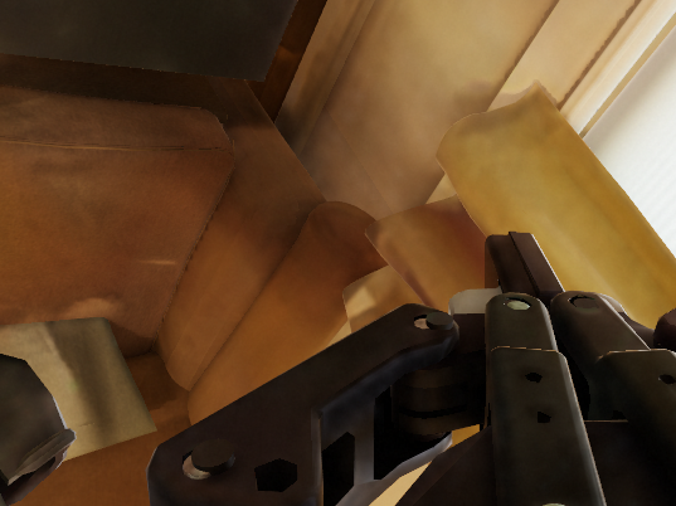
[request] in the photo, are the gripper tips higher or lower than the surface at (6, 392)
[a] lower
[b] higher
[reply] [b] higher
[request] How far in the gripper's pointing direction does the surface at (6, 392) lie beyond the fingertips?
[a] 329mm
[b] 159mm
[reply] [b] 159mm
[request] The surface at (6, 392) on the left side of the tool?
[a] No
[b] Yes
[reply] [b] Yes
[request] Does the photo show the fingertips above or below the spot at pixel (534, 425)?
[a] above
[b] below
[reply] [a] above
